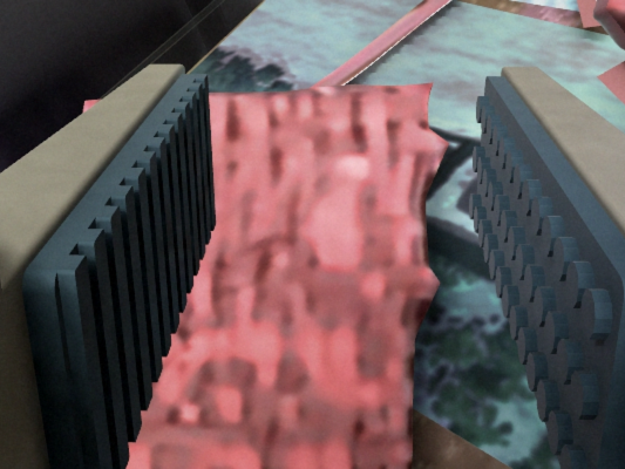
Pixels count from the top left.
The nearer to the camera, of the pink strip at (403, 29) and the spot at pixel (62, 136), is the spot at pixel (62, 136).
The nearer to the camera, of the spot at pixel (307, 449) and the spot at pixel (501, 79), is the spot at pixel (501, 79).
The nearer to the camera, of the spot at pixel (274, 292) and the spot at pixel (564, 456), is the spot at pixel (564, 456).
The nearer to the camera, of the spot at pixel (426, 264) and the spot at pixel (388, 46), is the spot at pixel (426, 264).
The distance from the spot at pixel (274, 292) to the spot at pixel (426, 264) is 35 mm.
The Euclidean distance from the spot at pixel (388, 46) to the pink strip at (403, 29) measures 8 mm.
